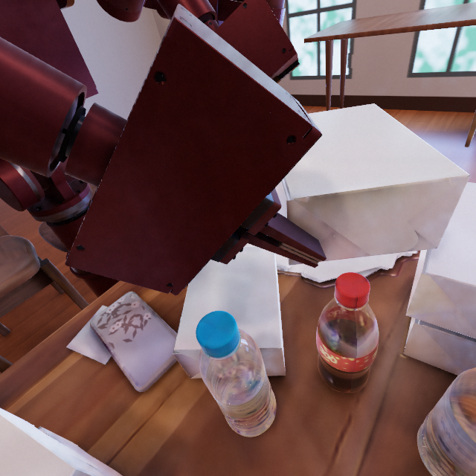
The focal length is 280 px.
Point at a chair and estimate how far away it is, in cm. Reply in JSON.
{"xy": [2, 285], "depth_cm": 104.0}
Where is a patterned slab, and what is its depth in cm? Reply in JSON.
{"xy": [143, 361], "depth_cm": 38.1}
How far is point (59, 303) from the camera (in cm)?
159.5
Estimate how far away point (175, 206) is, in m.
0.146
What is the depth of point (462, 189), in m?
0.192
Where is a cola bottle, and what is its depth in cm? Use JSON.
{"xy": [344, 369], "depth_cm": 26.7}
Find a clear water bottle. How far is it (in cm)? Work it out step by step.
Pixel: (256, 401)
Endpoints: (215, 399), (266, 372)
Size in pixels = sqrt((266 - 215)^2 + (399 - 372)^2) = 58 px
Physical size: about 4.9 cm
Depth = focal length * physical size / size in pixels = 280 * 4.9 / 58 = 23.7 cm
